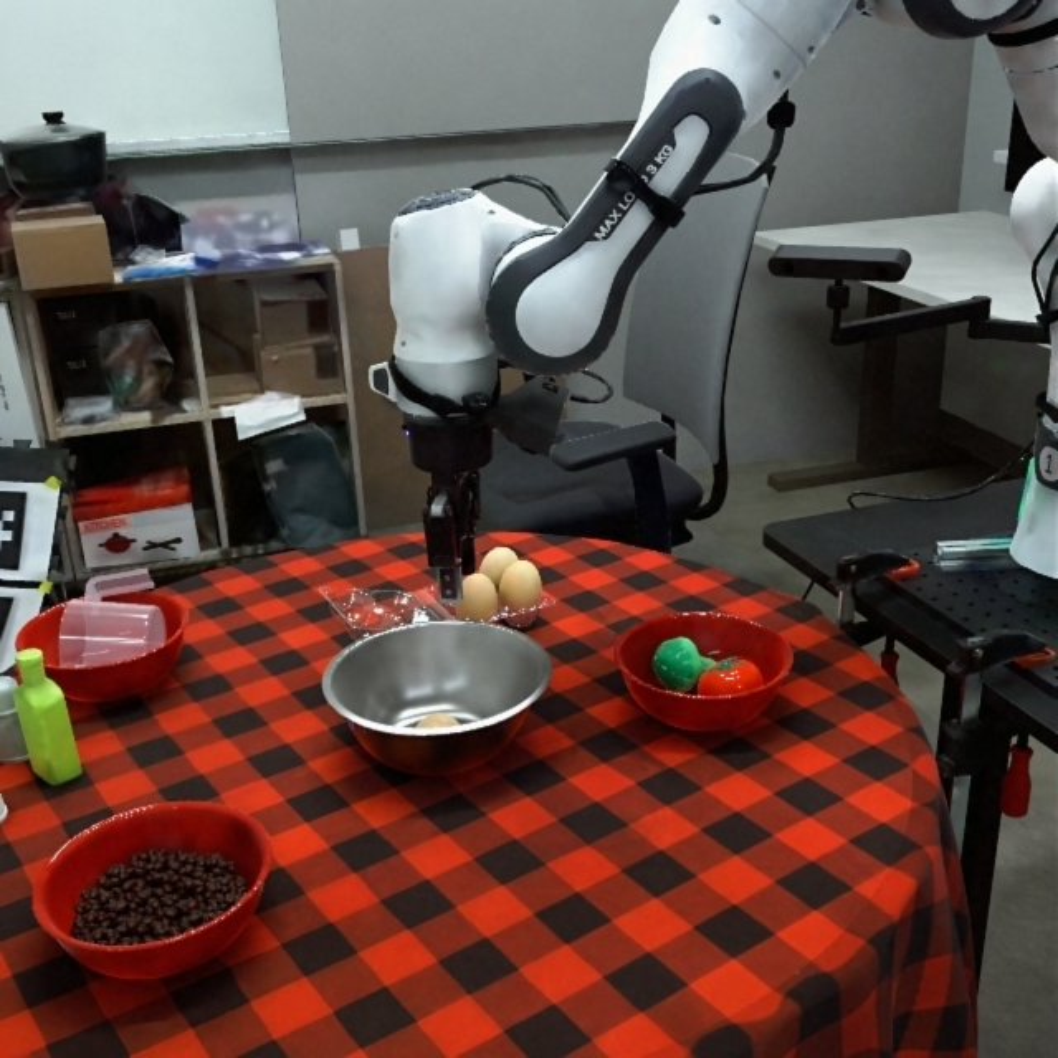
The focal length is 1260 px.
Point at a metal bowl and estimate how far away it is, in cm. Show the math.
Pixel: (379, 700)
Edge pixels: (326, 697), (538, 697)
Span in pixels = 538 − 326 = 212 px
True span ≈ 17.8 cm
Distance = focal length × true span ÷ span in pixels = 1260 × 17.8 ÷ 212 = 105.8 cm
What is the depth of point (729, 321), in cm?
228.8
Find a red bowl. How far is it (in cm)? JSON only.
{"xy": [167, 829], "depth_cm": 96.1}
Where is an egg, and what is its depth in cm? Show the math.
Pixel: (526, 581)
Edge pixels: (520, 560), (520, 610)
Span in pixels = 610 − 560 = 50 px
True span ≈ 5.1 cm
Distance = focal length × true span ÷ span in pixels = 1260 × 5.1 ÷ 50 = 128.5 cm
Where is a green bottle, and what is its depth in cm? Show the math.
Pixel: (43, 718)
Edge pixels: (27, 649), (60, 783)
Span in pixels = √((60 − 27)² + (783 − 649)²) = 138 px
True span ≈ 12.1 cm
Distance = focal length × true span ÷ span in pixels = 1260 × 12.1 ÷ 138 = 110.5 cm
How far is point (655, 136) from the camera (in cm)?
92.5
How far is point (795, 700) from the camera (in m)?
1.174
